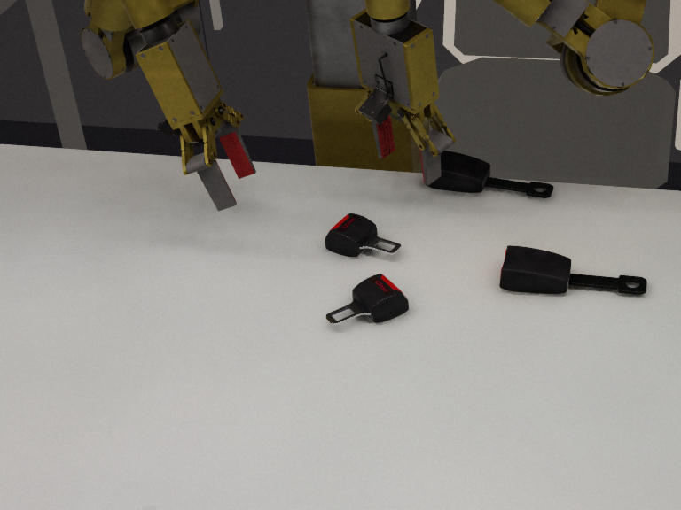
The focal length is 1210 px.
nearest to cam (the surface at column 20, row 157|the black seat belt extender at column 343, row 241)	The black seat belt extender at column 343, row 241
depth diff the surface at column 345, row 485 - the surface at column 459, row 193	-39 centimeters
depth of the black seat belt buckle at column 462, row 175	150 centimeters
